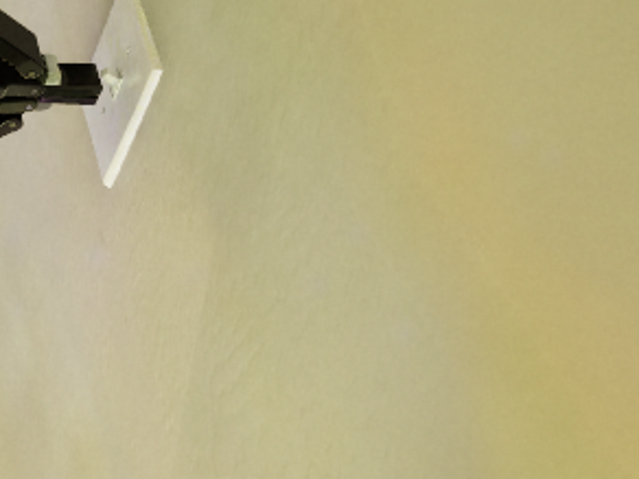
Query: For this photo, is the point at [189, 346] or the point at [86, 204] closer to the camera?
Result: The point at [189, 346].
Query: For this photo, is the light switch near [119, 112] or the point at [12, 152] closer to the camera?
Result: The light switch near [119, 112].
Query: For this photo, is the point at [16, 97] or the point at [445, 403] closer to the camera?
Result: The point at [445, 403].
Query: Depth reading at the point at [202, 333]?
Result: Approx. 744mm.
